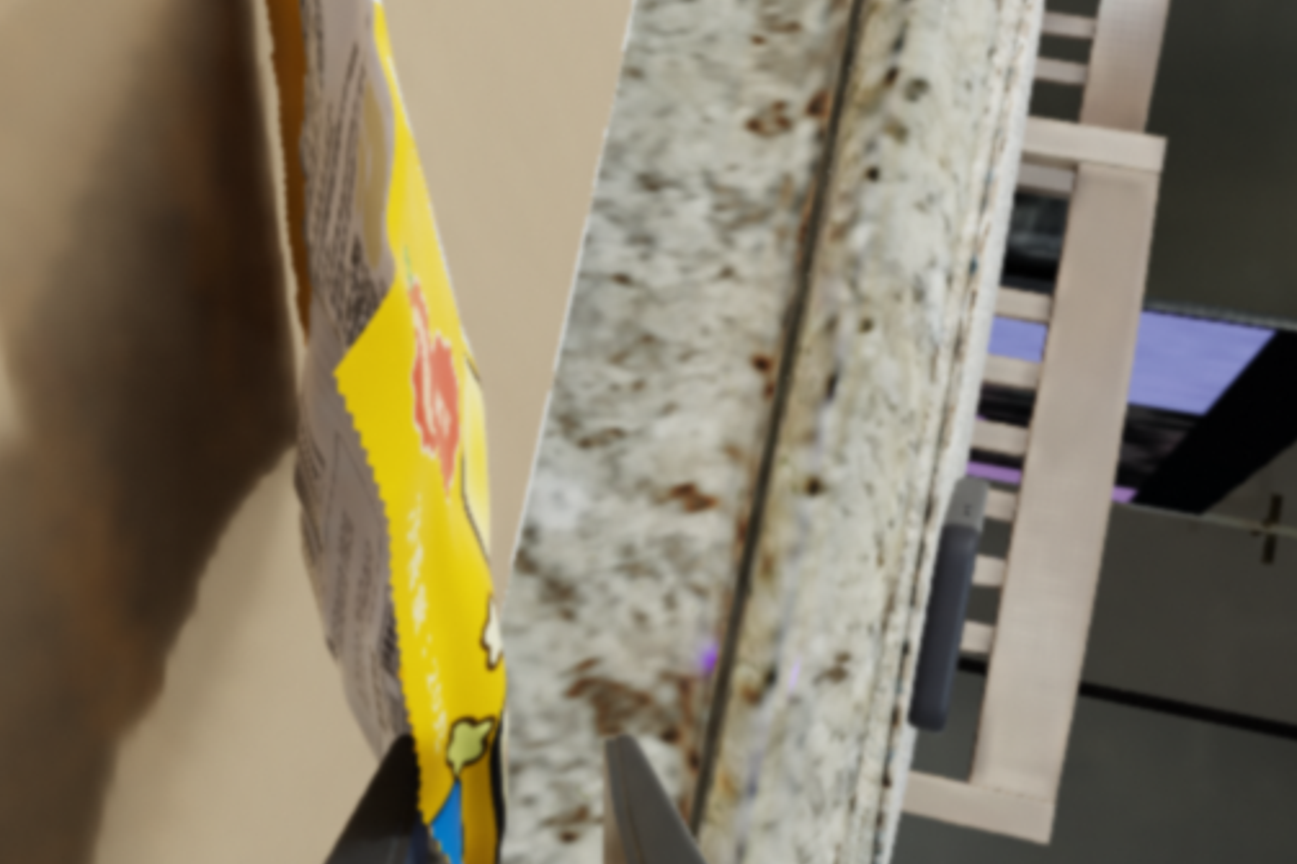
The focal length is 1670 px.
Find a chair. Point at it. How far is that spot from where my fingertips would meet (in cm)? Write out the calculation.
Where the fingertips would meet: at (516, 793), depth ≈ 15.4 cm
Chair: at (1040, 576), depth ≈ 108.8 cm
Ahead = object depth - fingertip depth = 108.8 - 15.4 = 93.4 cm
Right of the fingertips ≈ 34.3 cm
Down from the fingertips ≈ 7.9 cm
Distance = sqrt(ahead^2 + right^2 + down^2) = sqrt(93.4^2 + 34.3^2 + 7.9^2) = 99.8 cm
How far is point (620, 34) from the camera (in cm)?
37.1
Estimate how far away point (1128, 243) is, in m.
1.10
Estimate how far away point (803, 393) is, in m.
0.41
